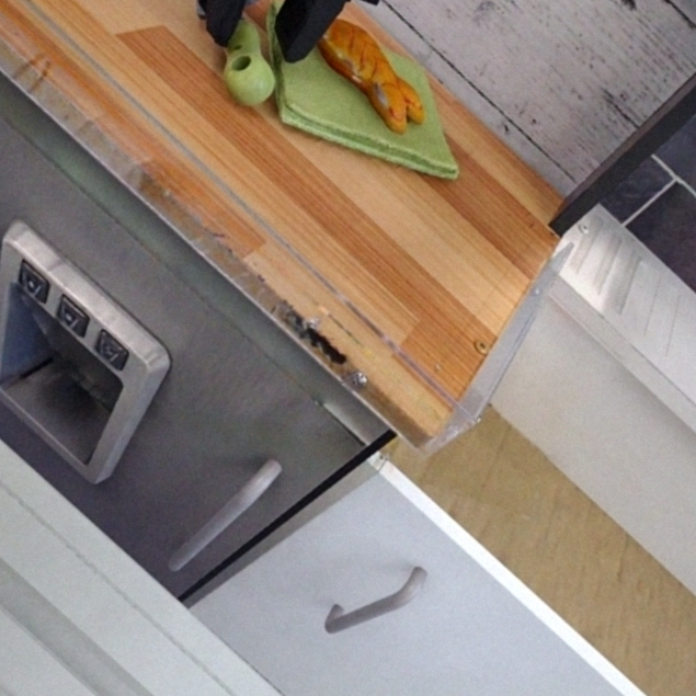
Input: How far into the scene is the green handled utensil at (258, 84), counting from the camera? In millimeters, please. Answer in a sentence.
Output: Looking through the camera, the green handled utensil at (258, 84) is about 281 millimeters away.
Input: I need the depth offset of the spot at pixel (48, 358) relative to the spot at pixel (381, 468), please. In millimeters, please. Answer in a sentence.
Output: Subtracting the depth of the spot at pixel (381, 468) from that of the spot at pixel (48, 358) gives 105 millimeters.
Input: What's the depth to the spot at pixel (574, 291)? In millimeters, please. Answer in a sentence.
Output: The spot at pixel (574, 291) sits 356 millimeters from the camera.
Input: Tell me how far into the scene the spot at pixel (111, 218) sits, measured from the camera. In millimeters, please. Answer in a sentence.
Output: Looking through the camera, the spot at pixel (111, 218) is about 303 millimeters away.
